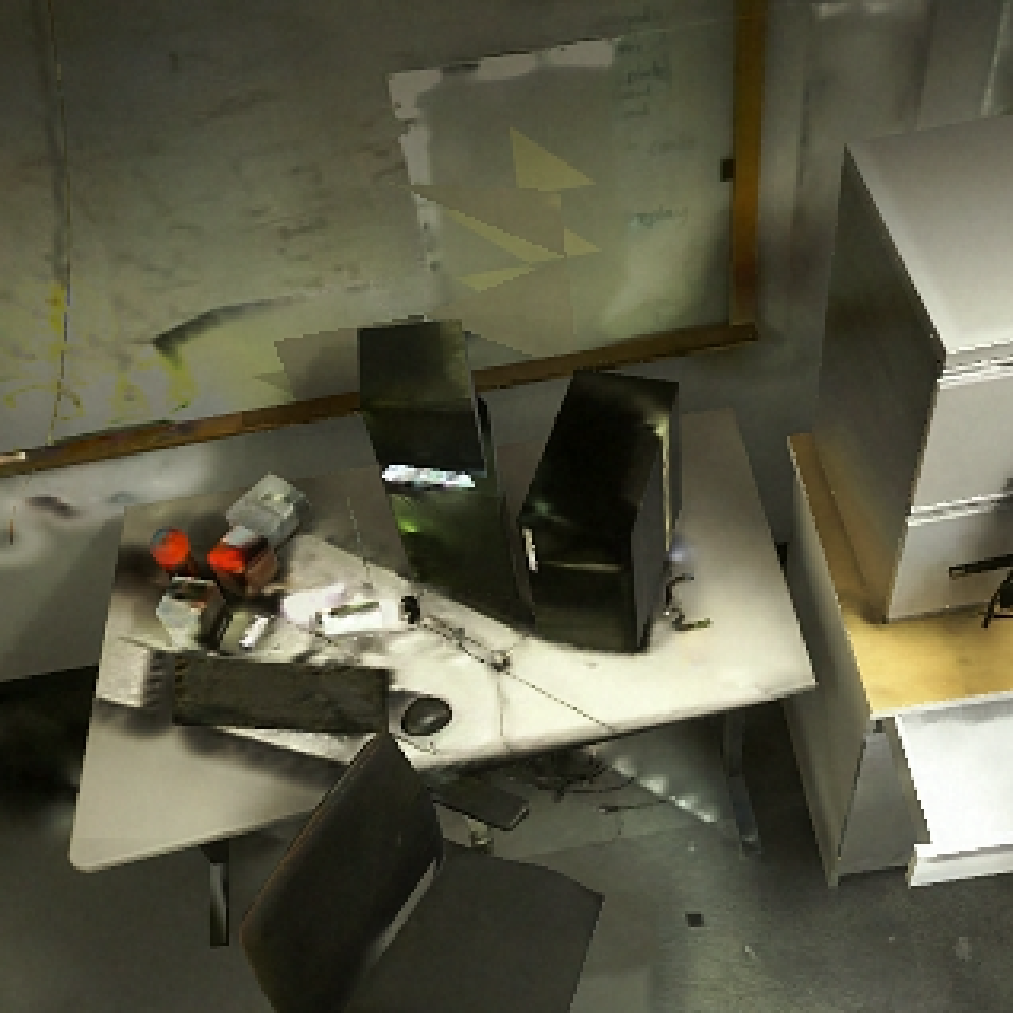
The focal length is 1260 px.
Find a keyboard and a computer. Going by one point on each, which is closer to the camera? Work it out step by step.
Keyboard: at (352, 699), depth ≈ 243.3 cm
Computer: at (613, 517), depth ≈ 218.8 cm
Compare the depths: 218.8 < 243.3
Answer: computer
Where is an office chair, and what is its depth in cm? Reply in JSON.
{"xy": [447, 966], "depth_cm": 240.6}
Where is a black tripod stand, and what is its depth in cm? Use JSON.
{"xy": [1011, 600], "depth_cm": 194.4}
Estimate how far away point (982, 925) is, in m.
2.833
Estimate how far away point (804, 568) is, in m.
2.637
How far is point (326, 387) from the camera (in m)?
2.636
